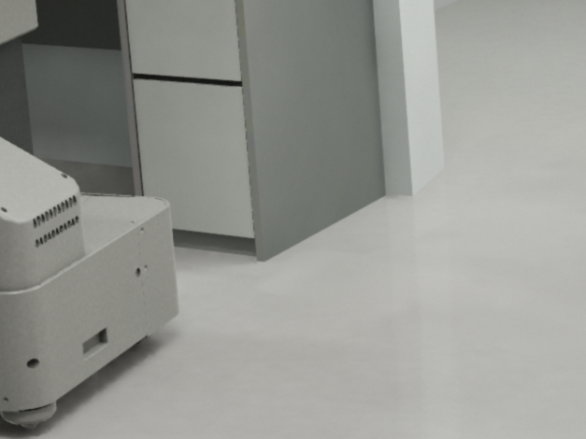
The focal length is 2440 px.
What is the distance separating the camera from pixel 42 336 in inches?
143.21

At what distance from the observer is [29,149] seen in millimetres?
3933

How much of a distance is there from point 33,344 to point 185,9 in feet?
3.105

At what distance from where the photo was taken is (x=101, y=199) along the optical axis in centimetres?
404.7

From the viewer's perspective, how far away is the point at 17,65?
3884 mm

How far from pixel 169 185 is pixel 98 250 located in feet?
2.419

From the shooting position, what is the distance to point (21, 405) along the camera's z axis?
3651mm

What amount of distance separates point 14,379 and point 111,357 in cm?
23.4

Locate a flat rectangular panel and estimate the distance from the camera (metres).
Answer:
[185,149], 4.456 metres

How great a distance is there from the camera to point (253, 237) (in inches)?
174.40

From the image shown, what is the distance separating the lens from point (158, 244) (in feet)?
12.970

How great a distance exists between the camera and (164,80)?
4444mm

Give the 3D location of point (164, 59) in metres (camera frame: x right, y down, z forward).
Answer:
(-0.234, -0.291, 4.424)

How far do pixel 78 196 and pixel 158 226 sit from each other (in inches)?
10.02

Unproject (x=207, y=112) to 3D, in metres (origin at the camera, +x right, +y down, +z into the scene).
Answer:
(-0.155, -0.193, 4.406)
